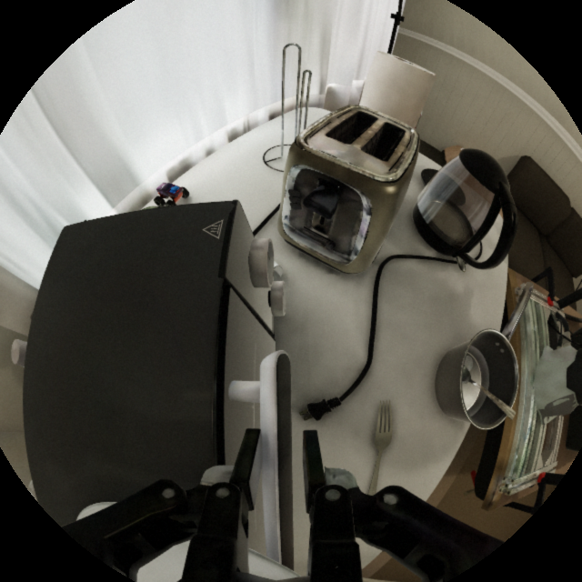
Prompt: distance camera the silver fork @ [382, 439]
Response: 25.9cm

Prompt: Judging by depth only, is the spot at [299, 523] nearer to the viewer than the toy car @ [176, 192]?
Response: Yes

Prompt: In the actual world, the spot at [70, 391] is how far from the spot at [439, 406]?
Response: 44.8cm

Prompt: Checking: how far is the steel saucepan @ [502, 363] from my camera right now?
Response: 25.6cm

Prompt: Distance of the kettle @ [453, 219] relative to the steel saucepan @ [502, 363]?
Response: 26.8cm

